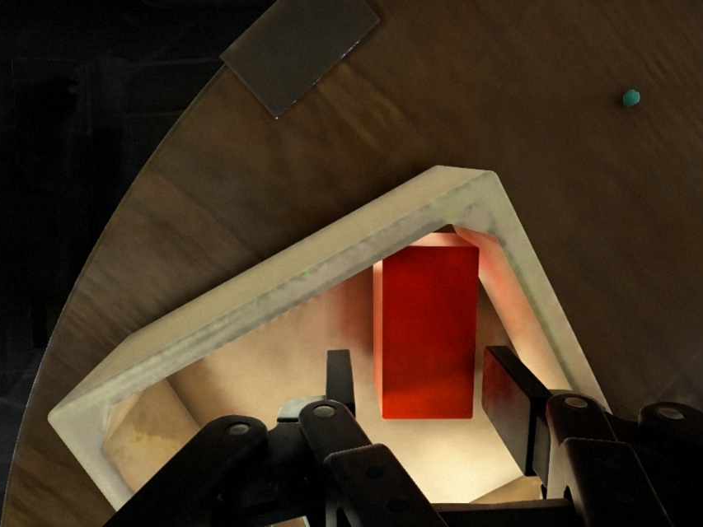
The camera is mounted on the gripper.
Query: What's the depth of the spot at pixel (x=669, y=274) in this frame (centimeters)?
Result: 20.3cm
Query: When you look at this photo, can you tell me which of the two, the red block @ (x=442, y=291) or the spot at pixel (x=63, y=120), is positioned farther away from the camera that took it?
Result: The spot at pixel (x=63, y=120)
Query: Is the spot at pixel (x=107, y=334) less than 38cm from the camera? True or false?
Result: True
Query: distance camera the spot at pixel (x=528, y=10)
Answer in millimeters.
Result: 180mm
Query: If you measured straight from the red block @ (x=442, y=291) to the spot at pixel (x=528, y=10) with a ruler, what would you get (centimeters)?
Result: 10.1cm
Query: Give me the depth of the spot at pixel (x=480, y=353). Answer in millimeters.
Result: 198mm
